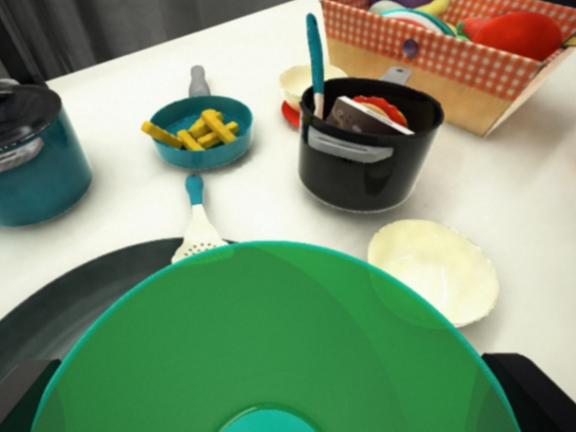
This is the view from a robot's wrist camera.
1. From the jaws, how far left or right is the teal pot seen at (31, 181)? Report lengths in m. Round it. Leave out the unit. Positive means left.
0.19
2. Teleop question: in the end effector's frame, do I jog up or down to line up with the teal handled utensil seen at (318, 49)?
up
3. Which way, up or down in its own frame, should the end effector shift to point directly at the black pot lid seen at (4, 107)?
up
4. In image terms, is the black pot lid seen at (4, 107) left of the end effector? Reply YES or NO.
YES
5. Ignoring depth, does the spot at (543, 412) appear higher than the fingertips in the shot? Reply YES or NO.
NO
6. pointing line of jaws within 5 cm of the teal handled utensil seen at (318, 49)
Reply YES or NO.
NO
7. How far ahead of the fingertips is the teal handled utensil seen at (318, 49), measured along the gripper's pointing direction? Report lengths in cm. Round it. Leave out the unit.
27
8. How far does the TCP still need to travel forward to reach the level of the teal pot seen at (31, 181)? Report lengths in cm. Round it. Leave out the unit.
22
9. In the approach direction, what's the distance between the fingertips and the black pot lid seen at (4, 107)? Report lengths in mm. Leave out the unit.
234
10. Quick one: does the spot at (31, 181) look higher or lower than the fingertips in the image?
higher
